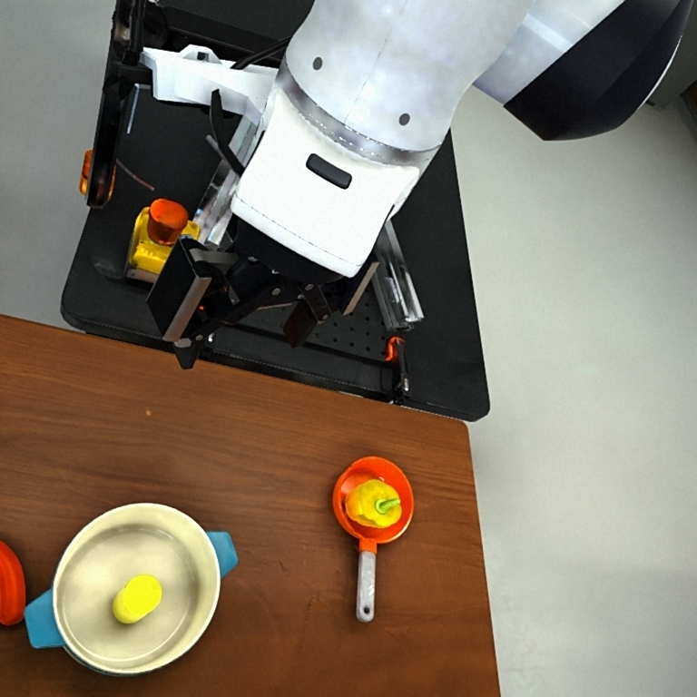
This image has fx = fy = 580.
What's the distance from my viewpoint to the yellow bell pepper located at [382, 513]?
56.1cm.
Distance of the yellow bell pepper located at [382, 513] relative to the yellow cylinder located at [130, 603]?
23.9cm.
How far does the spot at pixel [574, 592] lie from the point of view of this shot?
148.4cm.
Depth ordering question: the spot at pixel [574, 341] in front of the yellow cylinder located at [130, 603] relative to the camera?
No.
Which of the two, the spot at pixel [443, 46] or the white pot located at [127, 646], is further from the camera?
The white pot located at [127, 646].
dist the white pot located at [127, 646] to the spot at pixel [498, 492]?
122.0cm.
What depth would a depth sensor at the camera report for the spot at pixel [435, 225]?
100.1cm.
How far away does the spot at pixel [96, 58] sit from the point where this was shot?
160.3cm.
